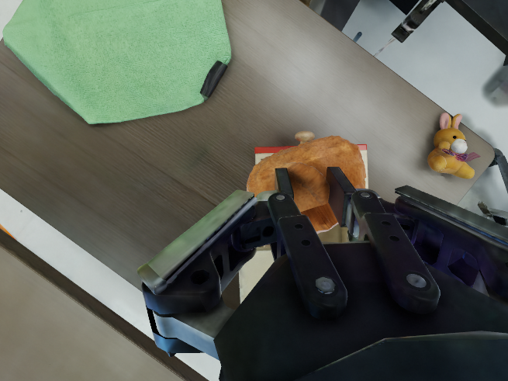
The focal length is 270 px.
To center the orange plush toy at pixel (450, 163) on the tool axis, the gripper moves 8 inches right and 2 inches down.
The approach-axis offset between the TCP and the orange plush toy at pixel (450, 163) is 6 inches.
